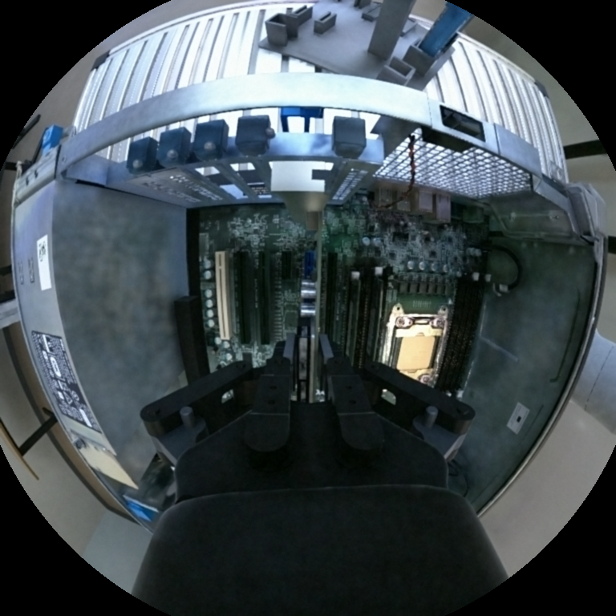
### What left/right and up/down correction puts the ram stick at column 354, row 314 dead ahead of the jaws?
42 mm right / 10 mm up

### What left/right and up/down correction puts the cpu at column 417, row 353 dead ahead of the jaws?
123 mm right / 41 mm down

### Compute the distance from the fingertips to the green ram stick at column 372, row 340.
85 mm

### Find the distance between the ram stick at column 354, row 314 and the camera.
199 mm

### Would the gripper still be short of the cpu at column 417, row 353 after advancing 160 mm in the direction it points? (yes/no)
No

